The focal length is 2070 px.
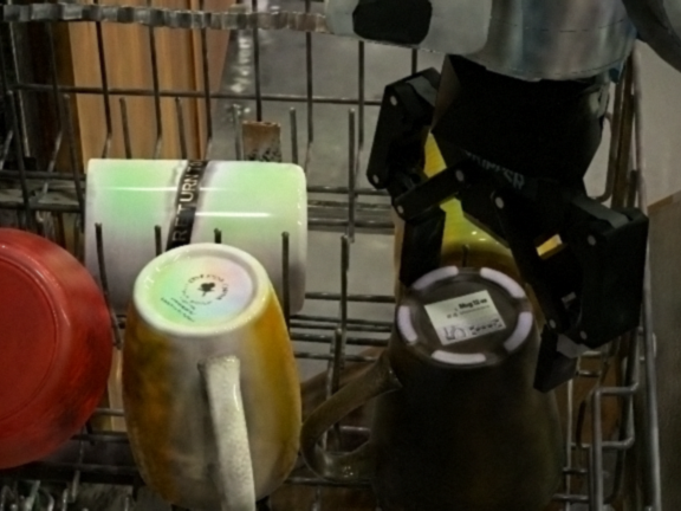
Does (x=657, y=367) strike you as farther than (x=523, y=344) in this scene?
Yes

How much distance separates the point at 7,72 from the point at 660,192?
40.05 inches

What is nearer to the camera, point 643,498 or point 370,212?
point 643,498

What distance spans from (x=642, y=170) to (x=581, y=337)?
14.1 centimetres

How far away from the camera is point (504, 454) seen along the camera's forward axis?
968 millimetres

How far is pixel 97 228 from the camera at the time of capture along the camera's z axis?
40.74 inches

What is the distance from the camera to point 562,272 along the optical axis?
89.9cm

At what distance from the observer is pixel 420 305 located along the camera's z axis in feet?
3.170

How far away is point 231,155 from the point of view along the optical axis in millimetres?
2186

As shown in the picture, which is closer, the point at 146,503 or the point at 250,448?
the point at 250,448

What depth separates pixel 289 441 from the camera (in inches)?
39.51

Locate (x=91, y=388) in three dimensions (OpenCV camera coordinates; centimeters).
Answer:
(-12.1, 6.5, 100.0)

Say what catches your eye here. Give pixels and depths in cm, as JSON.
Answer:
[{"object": "yellow mug", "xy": [180, 349], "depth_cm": 94.3}, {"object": "dark brown mug", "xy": [454, 341], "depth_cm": 94.9}]

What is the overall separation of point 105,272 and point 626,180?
275 millimetres

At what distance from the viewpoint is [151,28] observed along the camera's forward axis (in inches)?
47.70

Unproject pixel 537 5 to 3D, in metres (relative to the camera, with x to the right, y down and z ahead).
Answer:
(0.077, -0.097, 0.806)

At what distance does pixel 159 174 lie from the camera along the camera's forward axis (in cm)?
108.8

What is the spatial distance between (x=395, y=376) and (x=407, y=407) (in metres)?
0.015
